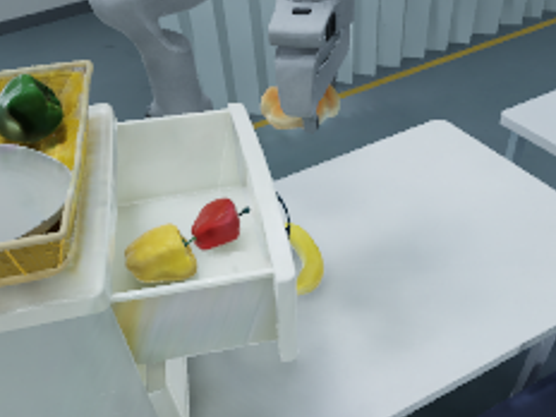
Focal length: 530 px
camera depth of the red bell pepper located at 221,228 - 30.3 in.
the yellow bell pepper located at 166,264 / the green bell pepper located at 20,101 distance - 10.5 in.
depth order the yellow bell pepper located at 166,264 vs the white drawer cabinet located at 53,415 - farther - The yellow bell pepper.
